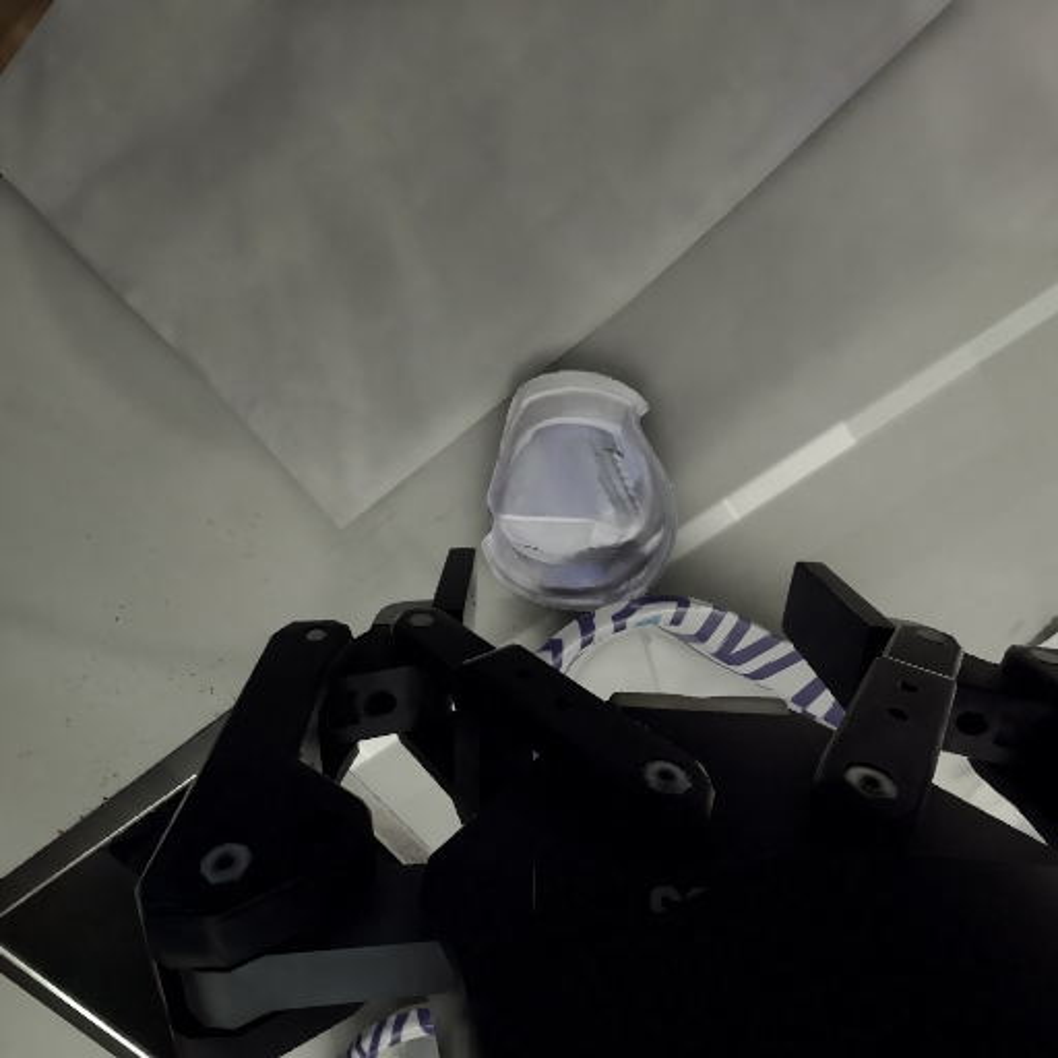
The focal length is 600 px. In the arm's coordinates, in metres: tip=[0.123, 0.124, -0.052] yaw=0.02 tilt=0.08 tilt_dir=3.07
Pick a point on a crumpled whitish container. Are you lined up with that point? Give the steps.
Crumpled whitish container: pixel (581, 414)
Spot straight below the gripper: (614, 518)
Offset right in the picture ≈ -0.015 m
Offset up in the picture ≈ 0.035 m
Picture right, in the arm's axes = (cos(yaw), sin(yaw)) = (cos(0.02), sin(0.02)) = (1.000, 0.020)
Picture up, in the arm's axes = (-sin(yaw), cos(yaw)) = (-0.020, 1.000)
Move = offset right × picture right + offset up × picture up = -0.015 × (1.000, 0.020) + 0.035 × (-0.020, 1.000) = (-0.016, 0.035) m
New position = tip + move = (0.123, 0.124) + (-0.016, 0.035) = (0.107, 0.159) m
Distance to move = √((-0.016)² + 0.035²) = 0.038 m
Lined up (within 0.02 m)? 0.038 ≥ 0.02, so no
